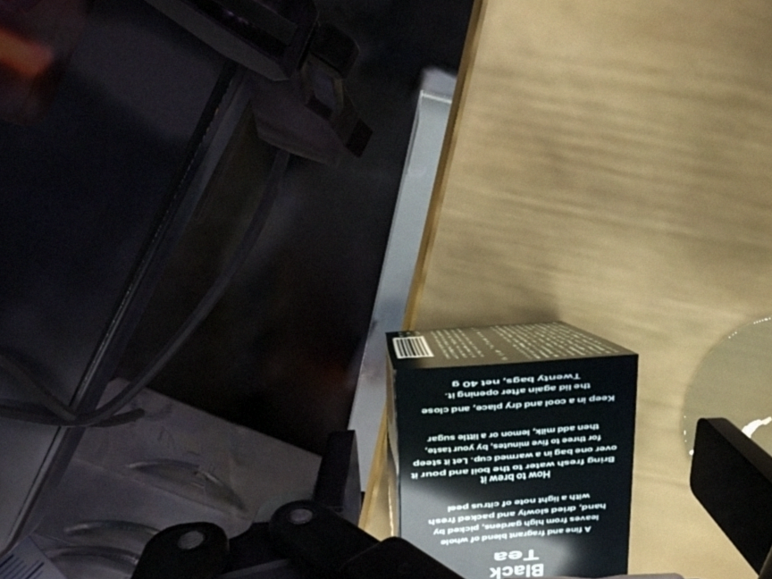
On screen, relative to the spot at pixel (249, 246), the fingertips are lower.
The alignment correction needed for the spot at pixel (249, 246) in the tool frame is 0.076 meters to the left and 0.050 meters up.
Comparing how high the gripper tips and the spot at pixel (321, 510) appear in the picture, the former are higher.
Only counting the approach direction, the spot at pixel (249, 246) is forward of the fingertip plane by 0.025 meters.
